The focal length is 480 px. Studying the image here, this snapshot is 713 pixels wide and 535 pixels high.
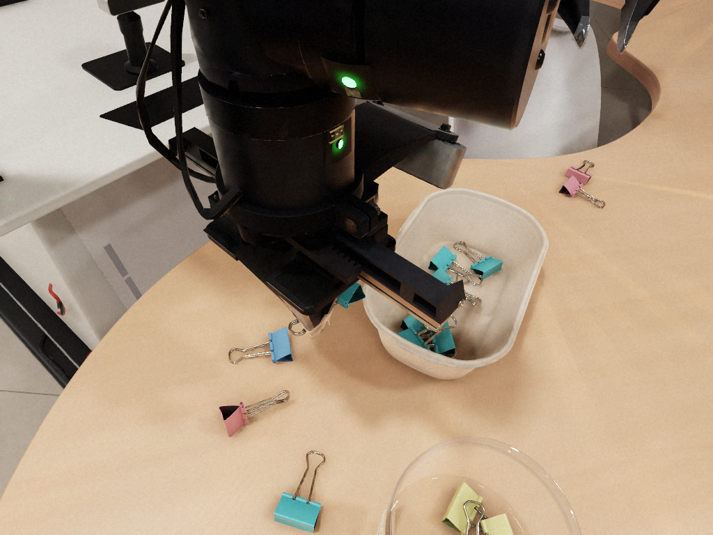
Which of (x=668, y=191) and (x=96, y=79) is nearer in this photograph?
(x=668, y=191)

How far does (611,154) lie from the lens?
600 millimetres

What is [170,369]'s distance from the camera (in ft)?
1.185

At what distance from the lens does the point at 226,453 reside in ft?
1.058

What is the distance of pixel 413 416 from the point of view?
349 millimetres

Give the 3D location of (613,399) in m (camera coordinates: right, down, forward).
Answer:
(0.196, 0.101, 0.370)

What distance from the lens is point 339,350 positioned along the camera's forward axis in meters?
0.383

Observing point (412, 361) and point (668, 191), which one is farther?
point (668, 191)

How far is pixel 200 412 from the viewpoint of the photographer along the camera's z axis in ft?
1.117

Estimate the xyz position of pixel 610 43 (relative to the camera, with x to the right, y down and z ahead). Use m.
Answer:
(0.450, -0.396, 0.854)

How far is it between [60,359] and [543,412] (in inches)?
41.63

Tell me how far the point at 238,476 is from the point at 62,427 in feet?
0.415

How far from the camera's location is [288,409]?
346 millimetres

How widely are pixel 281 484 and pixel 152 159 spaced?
0.406 meters

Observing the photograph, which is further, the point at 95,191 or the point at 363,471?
the point at 95,191

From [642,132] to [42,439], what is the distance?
732mm

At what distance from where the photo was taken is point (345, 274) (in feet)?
0.636
